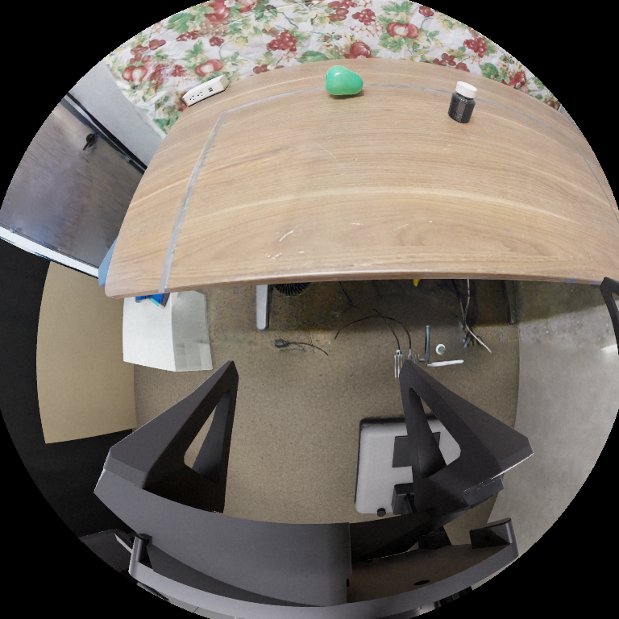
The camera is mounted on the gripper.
Work out how far the spot at pixel (311,185) is from the camera's viewpoint. Measure in millimetres. Return JSON.
Answer:
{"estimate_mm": 265}
How far from the camera would you say the green fruit at (344,83) is? Measure in millimetres. Return JSON.
Answer:
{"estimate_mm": 261}
Report the point-to-point distance between the medicine bottle at (460,112) and the green fruit at (344,83). Measure in millimetres. Return JSON.
Answer:
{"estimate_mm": 220}
Compute the depth of the medicine bottle at (460,112) in camera coordinates. Measure in millimetres. Return JSON.
Answer:
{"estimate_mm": 222}
